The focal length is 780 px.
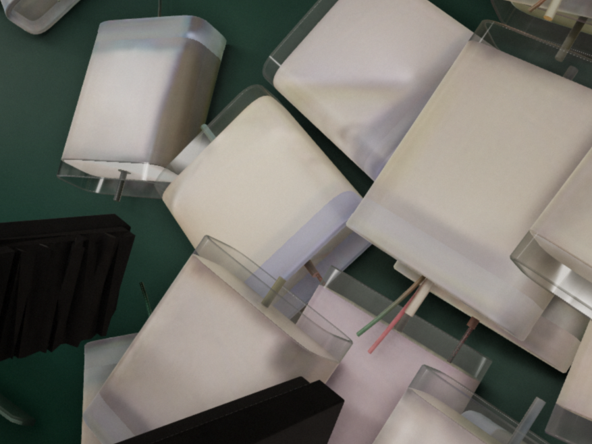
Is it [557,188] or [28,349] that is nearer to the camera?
[557,188]

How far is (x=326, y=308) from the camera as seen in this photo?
17.5cm

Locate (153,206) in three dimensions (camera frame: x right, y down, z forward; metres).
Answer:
(-0.043, -0.005, 0.232)

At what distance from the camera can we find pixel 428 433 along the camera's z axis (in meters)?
0.138

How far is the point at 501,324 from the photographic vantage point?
0.456 ft

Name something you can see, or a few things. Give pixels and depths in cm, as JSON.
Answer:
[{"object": "white rounded block", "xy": [144, 75], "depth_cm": 22.5}]

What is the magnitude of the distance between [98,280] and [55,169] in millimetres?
97

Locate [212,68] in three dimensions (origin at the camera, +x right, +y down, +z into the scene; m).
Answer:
(-0.025, -0.045, 0.229)

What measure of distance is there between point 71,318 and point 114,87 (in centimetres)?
8.3

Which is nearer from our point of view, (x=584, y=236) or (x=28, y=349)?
(x=584, y=236)

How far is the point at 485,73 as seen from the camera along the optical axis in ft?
0.504

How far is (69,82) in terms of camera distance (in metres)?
0.266

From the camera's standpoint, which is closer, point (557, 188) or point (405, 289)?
point (557, 188)

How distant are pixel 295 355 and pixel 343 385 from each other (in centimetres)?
1.8

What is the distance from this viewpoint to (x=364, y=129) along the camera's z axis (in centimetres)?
18.4

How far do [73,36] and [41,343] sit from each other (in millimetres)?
139

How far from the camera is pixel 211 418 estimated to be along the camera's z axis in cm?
12.4

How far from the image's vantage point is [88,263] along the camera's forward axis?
16.9cm
